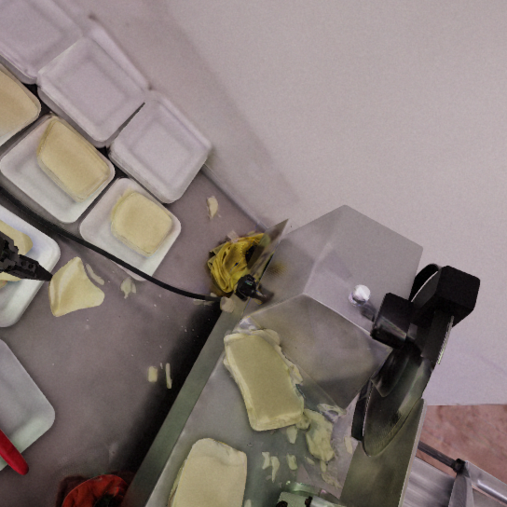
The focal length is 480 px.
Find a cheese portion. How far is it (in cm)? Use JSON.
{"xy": [81, 181], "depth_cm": 79.0}
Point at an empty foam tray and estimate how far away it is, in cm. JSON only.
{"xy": [144, 135], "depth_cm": 87.5}
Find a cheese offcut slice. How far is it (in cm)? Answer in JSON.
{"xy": [76, 287], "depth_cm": 63.6}
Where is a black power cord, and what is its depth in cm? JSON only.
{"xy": [195, 295], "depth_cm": 79.0}
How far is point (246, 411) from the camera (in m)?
0.722
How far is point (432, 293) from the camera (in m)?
0.572
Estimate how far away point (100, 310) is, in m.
0.774
